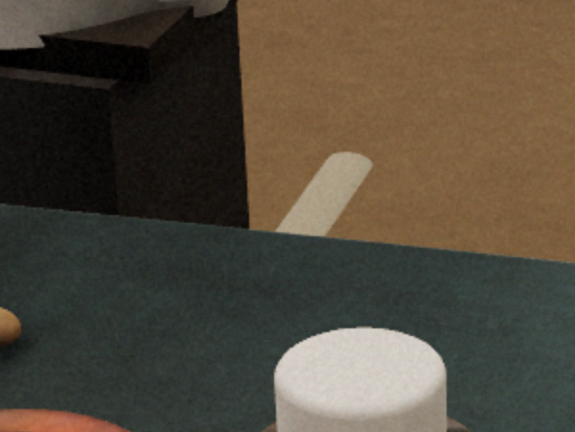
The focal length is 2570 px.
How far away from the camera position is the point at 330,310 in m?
0.893

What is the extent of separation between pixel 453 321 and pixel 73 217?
6.49 inches

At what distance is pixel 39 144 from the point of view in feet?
3.619

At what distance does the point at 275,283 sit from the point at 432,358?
41.4 cm

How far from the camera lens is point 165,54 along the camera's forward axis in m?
1.091

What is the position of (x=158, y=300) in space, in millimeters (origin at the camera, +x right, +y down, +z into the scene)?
(-46, 30, 905)

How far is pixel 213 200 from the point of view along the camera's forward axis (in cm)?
120.4

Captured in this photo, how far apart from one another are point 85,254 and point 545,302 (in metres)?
0.170

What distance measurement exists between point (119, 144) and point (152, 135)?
3.4cm

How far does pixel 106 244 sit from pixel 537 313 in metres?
0.166

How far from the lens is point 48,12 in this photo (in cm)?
108.9

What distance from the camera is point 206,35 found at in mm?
1170

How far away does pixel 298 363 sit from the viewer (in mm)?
500

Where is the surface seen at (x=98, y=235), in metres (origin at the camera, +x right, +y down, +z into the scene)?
(-0.070, 0.007, 0.952)

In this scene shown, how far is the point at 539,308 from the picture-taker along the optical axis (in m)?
0.888

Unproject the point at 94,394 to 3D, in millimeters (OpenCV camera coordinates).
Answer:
(-64, 59, 848)

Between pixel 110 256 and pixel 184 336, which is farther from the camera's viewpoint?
pixel 110 256

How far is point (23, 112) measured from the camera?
1.098m

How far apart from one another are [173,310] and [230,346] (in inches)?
1.35
